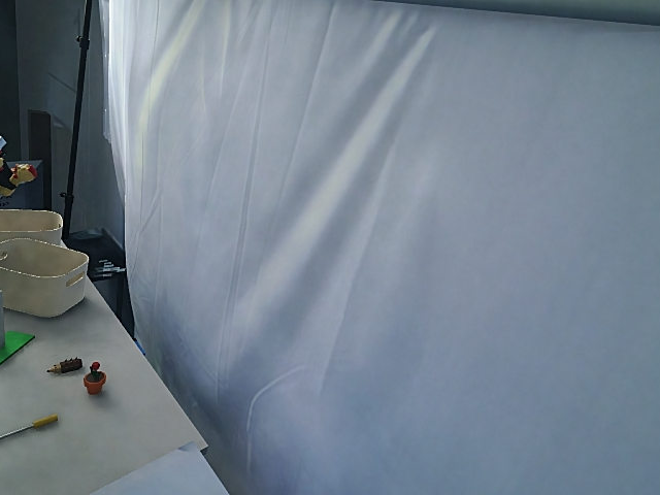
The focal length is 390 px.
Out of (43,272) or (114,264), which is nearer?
(43,272)

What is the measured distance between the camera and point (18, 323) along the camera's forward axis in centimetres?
115.0

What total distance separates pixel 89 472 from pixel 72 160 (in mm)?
1403

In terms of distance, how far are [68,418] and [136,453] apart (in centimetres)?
18.5

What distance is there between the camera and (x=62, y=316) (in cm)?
121.7

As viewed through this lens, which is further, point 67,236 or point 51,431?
point 67,236

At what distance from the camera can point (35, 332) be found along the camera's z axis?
1.133 m

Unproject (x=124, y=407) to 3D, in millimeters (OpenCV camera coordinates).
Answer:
(-492, 387, 974)

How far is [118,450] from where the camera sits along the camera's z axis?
87.4 centimetres

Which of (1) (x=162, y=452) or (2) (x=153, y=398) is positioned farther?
(2) (x=153, y=398)

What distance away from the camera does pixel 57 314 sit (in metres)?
1.199

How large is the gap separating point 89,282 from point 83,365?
429 millimetres

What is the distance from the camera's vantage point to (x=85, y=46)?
5.235 ft

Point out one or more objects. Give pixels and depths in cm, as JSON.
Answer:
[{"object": "rod", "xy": [41, 423], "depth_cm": 88.0}, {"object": "tulip pot", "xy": [90, 381], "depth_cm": 96.9}]

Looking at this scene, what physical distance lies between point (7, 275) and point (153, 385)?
1.680 ft

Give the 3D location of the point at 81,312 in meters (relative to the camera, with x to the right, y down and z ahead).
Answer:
(-0.756, 0.201, 1.249)

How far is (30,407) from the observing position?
3.024 ft

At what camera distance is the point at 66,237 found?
6.201 feet
